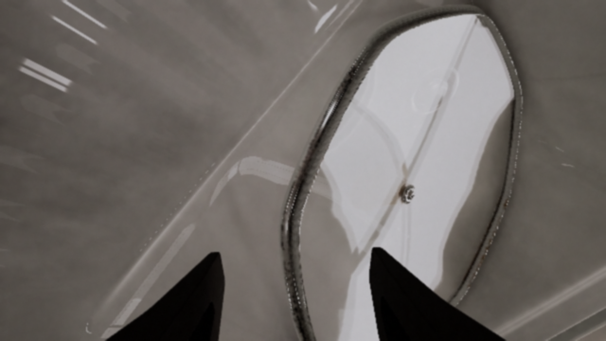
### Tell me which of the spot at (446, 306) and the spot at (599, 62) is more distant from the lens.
The spot at (599, 62)

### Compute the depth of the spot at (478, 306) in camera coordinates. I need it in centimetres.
38.5 centimetres

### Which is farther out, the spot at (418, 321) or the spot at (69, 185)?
The spot at (69, 185)

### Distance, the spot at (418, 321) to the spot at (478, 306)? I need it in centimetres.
38.8 centimetres

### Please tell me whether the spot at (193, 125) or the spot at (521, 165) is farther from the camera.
The spot at (521, 165)

